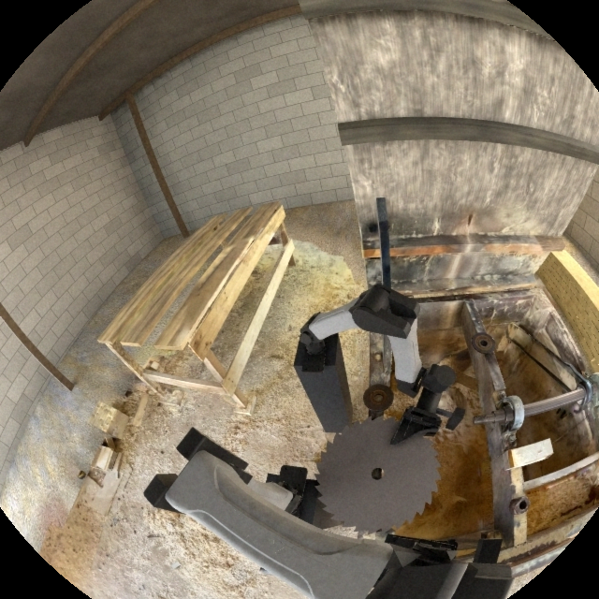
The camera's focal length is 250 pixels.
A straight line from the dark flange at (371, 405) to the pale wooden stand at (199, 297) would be 96.4 centimetres long.
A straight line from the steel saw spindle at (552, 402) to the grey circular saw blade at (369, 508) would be 57.0 centimetres long.
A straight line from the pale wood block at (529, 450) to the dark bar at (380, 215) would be 72.7 centimetres long.
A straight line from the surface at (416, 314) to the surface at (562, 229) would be 70.1 centimetres long.
